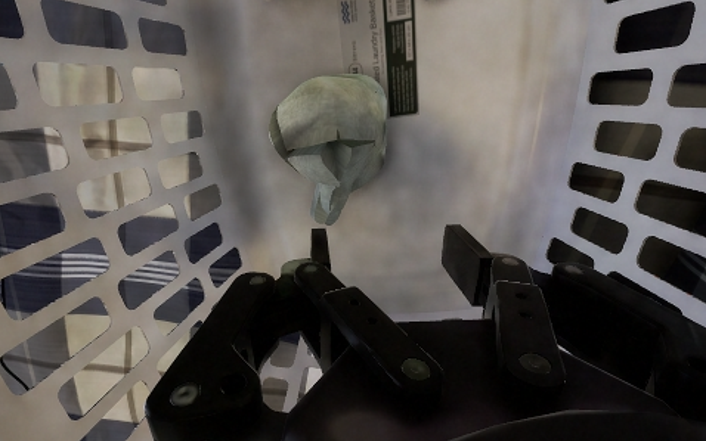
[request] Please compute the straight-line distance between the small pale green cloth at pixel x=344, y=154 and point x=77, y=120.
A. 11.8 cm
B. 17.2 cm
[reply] B
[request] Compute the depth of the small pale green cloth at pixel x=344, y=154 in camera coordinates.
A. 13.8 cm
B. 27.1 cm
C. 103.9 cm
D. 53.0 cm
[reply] B
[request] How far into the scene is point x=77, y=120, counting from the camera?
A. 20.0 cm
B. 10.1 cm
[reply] A
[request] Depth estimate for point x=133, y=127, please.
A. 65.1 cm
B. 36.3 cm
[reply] B
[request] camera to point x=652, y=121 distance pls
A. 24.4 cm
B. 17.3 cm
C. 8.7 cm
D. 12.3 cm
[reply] A
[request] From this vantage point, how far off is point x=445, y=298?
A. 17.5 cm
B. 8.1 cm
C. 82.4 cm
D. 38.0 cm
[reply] D
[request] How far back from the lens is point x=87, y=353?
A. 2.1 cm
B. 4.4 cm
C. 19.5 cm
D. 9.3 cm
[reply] C
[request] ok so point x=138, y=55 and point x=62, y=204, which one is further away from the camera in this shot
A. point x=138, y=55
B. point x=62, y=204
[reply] A
